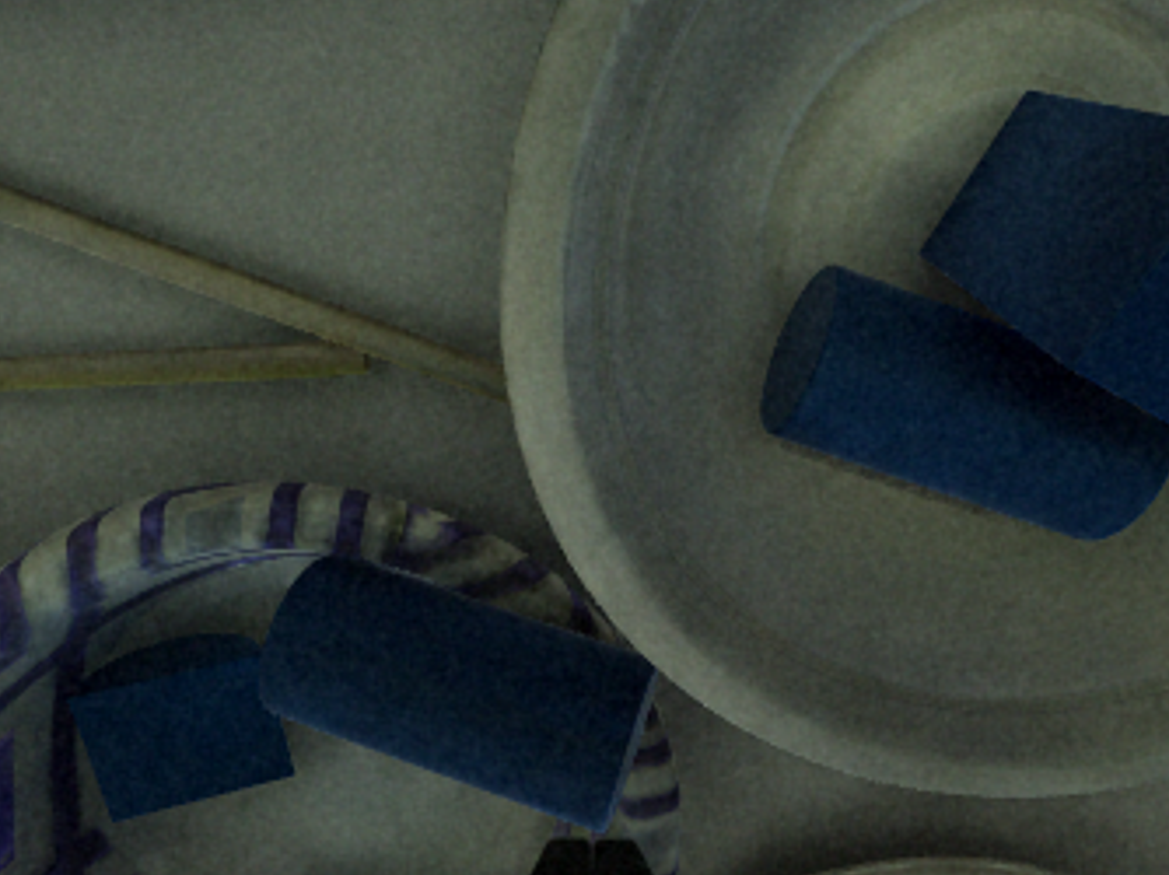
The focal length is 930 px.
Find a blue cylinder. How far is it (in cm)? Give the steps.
Pixel: (1055, 463)
Edge pixels: (777, 341), (1168, 473)
Apparent size = √((1168 - 777)² + (473 - 341)²) = 413 px
True size ≈ 6.5 cm
Depth = focal length · true size / apparent size = 930 · 6.5 / 413 = 14.6 cm
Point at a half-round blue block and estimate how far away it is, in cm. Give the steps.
Pixel: (180, 736)
Edge pixels: (155, 644), (200, 800)
Apparent size = √((200 - 155)² + (800 - 644)²) = 162 px
True size ≈ 3.3 cm
Depth = focal length · true size / apparent size = 930 · 3.3 / 162 = 18.9 cm
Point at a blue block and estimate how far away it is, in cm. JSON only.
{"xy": [1041, 229], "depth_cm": 12.7}
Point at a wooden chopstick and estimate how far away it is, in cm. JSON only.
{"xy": [190, 267], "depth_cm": 16.3}
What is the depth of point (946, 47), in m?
0.147
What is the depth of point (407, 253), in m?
0.167
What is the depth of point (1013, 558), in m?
0.172
